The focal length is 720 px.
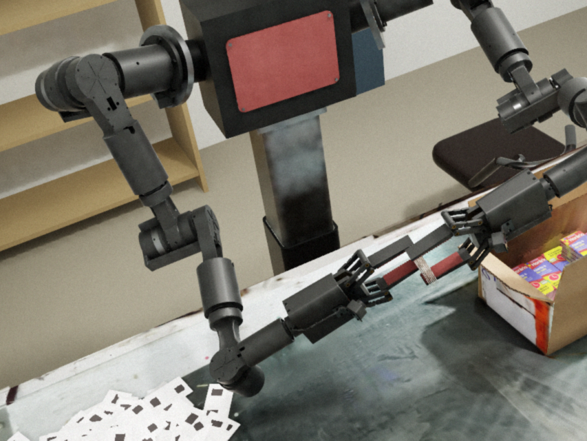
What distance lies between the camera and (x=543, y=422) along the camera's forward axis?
1.193 m

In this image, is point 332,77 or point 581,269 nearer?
point 581,269

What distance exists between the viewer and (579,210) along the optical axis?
1.445 m

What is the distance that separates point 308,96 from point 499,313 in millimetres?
603

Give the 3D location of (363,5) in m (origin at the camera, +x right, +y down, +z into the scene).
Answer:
(0.144, -0.447, 1.488)

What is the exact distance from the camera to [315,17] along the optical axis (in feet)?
4.785

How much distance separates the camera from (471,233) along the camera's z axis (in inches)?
43.36

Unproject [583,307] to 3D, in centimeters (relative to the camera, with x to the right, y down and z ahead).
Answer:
(51.2, 15.4, 126.8)

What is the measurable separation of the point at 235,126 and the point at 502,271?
63.0 cm

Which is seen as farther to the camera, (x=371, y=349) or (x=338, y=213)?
(x=338, y=213)

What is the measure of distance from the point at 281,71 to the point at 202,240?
40.4cm

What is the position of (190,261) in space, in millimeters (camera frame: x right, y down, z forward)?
(-434, 172, 3002)

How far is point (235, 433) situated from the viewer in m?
1.258

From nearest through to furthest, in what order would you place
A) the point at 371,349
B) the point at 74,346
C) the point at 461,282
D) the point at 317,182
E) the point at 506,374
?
1. the point at 506,374
2. the point at 371,349
3. the point at 461,282
4. the point at 317,182
5. the point at 74,346

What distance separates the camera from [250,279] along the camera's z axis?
286.4 centimetres

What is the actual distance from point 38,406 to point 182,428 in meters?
0.305

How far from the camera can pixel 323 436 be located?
122.9 centimetres

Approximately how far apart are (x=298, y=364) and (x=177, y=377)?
0.761 feet

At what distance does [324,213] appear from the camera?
1.768 metres

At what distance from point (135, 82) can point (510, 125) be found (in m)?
0.724

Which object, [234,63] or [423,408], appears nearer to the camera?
[423,408]

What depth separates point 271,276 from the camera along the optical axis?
2.859m

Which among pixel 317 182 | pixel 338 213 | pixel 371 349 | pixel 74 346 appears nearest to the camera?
pixel 371 349
